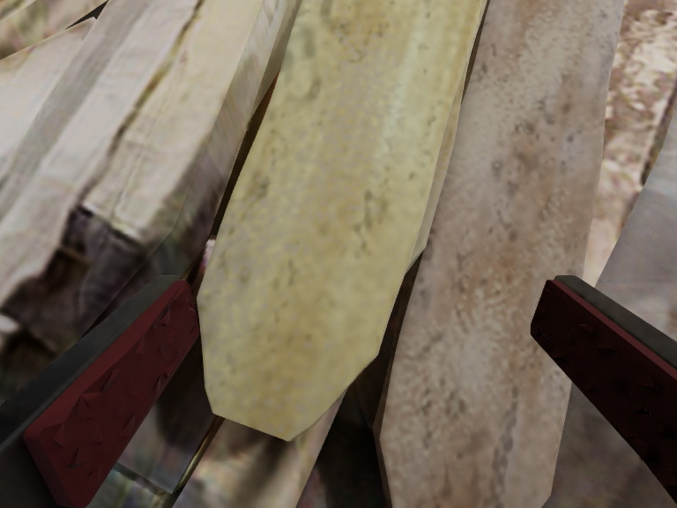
the depth at the yellow wood slat at pixel (273, 262)?
0.125 m
Tell which is farther away: the point at (280, 299) or the point at (50, 154).
the point at (50, 154)
Tell me how far into the scene the point at (180, 220) sits, measured from the camera.
0.131 m
Please report the distance between the lens and the point at (480, 492).
0.135 m
Which is closer: the point at (104, 199), the point at (584, 282)?
the point at (584, 282)
Depth of the point at (517, 5) from the viewer?
0.186 m
